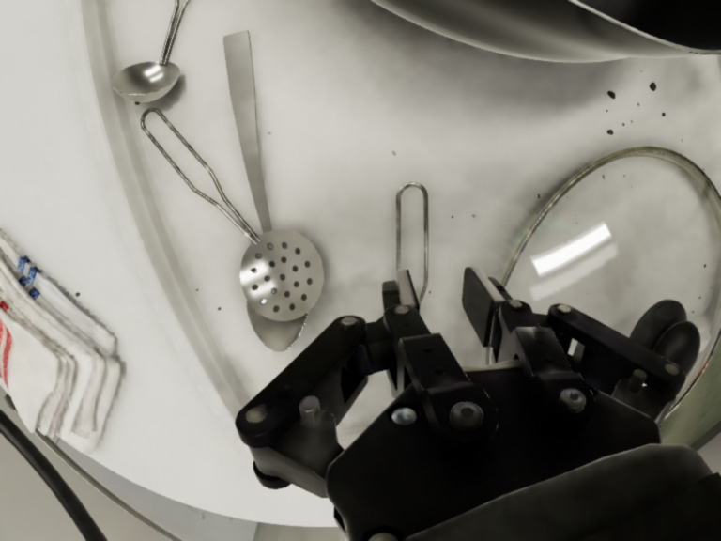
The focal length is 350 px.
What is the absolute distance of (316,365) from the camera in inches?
3.73

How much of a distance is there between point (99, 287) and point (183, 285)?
0.088 m

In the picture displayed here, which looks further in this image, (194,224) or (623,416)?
(194,224)

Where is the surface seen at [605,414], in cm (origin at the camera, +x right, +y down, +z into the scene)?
(6.1, 3.6, 6.7)

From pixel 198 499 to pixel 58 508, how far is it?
621 mm

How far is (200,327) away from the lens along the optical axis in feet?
0.651

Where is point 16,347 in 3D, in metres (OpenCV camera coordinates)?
(-0.286, 0.064, 0.185)

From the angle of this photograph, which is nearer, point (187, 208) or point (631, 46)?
point (631, 46)

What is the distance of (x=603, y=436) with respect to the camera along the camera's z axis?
0.202ft

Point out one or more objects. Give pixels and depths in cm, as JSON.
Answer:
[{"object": "small steel utensil", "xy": [128, 83], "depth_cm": 14.0}, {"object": "wire-handled utensil", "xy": [279, 298], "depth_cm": 18.9}, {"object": "metal utensil", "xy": [245, 105], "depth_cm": 15.7}, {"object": "folded towel", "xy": [40, 353], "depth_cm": 17.0}]

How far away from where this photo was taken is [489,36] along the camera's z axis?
103 mm

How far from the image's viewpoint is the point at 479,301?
14.1 centimetres

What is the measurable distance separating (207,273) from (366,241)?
0.097 meters

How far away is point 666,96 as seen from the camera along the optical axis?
0.147 metres

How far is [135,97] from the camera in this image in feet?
0.428

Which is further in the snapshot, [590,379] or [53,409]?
[53,409]

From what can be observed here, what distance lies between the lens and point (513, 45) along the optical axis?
0.346 feet
